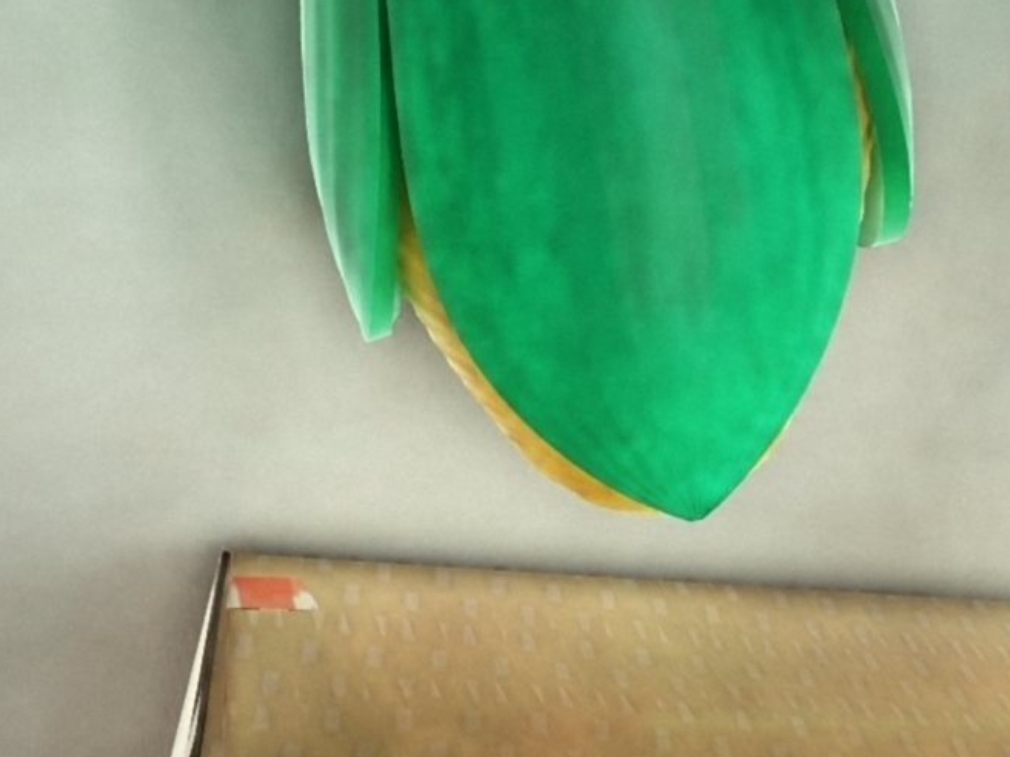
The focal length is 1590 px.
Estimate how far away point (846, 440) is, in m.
0.186
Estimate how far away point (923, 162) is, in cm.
15.9
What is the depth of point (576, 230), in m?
0.103
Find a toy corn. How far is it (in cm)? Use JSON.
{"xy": [471, 14], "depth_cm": 9.4}
